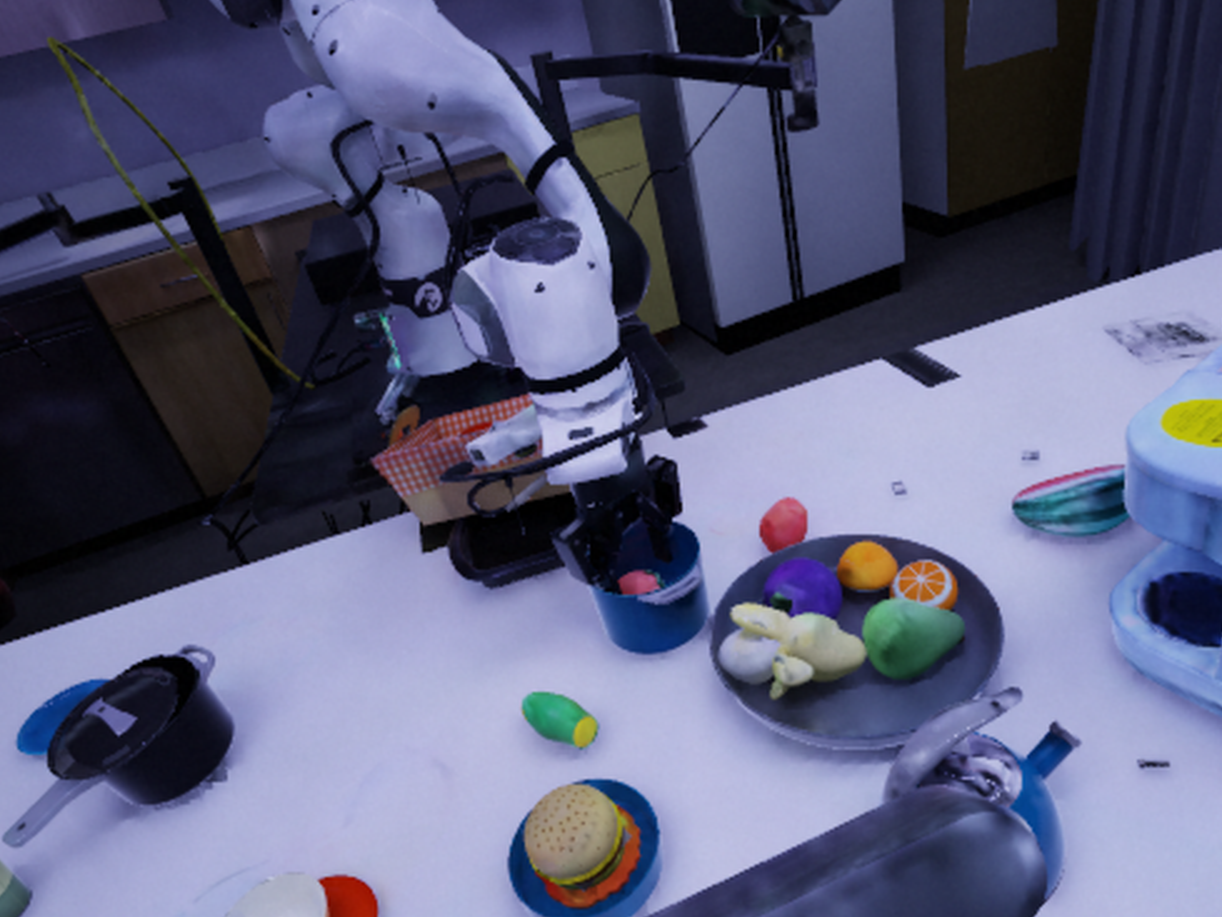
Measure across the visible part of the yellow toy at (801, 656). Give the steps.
Actual size ≈ 11.4 cm
Edge pixels: (722, 645), (859, 665)
Size in the image = √((859 − 722)² + (665 − 645)²) = 138 px
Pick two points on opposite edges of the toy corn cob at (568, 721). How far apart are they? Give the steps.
Actual size ≈ 6.8 cm
Edge pixels: (522, 706), (596, 731)
Size in the image = √((596 − 522)² + (731 − 706)²) = 78 px
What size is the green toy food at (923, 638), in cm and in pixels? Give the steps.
Actual size ≈ 8.5 cm
Edge pixels: (864, 638), (963, 638)
Size in the image = 963 − 864 = 99 px
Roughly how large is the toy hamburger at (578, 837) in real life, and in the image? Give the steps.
Actual size ≈ 8.2 cm
Edge pixels: (552, 792), (613, 894)
Size in the image = √((613 − 552)² + (894 − 792)²) = 119 px
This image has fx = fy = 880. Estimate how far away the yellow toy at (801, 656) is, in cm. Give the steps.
Distance from the camera = focal length × actual size ÷ size in the image = 880 × 11.4 ÷ 138 = 72.7 cm
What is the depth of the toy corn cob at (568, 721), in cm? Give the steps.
Distance from the camera = focal length × actual size ÷ size in the image = 880 × 6.8 ÷ 78 = 76.7 cm
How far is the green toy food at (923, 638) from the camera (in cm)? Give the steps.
Distance from the camera = focal length × actual size ÷ size in the image = 880 × 8.5 ÷ 99 = 75.6 cm
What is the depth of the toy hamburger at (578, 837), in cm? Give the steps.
Distance from the camera = focal length × actual size ÷ size in the image = 880 × 8.2 ÷ 119 = 60.6 cm
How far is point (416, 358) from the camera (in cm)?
125.0
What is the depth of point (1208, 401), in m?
0.642
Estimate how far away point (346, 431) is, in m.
1.283
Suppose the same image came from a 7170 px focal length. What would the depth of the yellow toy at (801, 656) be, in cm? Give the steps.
Distance from the camera = focal length × actual size ÷ size in the image = 7170 × 11.4 ÷ 138 = 592.3 cm
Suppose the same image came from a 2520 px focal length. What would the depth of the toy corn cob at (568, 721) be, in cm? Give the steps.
Distance from the camera = focal length × actual size ÷ size in the image = 2520 × 6.8 ÷ 78 = 219.7 cm
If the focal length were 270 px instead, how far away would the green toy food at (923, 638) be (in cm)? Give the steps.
Distance from the camera = focal length × actual size ÷ size in the image = 270 × 8.5 ÷ 99 = 23.2 cm
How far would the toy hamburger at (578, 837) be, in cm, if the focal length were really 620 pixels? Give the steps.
Distance from the camera = focal length × actual size ÷ size in the image = 620 × 8.2 ÷ 119 = 42.7 cm
